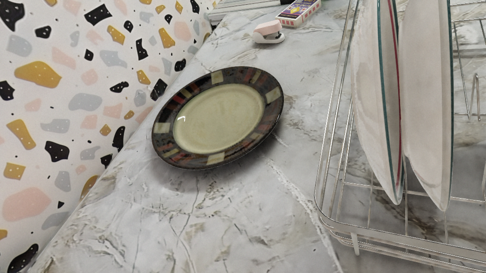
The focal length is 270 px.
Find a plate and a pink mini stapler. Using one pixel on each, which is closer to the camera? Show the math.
Plate: at (213, 109), depth ≈ 46.7 cm
Pink mini stapler: at (273, 27), depth ≈ 53.3 cm
Depths: 46.7 < 53.3
Answer: plate
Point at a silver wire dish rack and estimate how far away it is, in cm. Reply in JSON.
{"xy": [428, 245], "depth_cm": 15.6}
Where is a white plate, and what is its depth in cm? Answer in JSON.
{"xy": [421, 42], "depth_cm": 15.8}
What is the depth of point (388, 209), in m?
0.28
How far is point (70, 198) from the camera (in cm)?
47.9
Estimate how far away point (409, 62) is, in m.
0.17
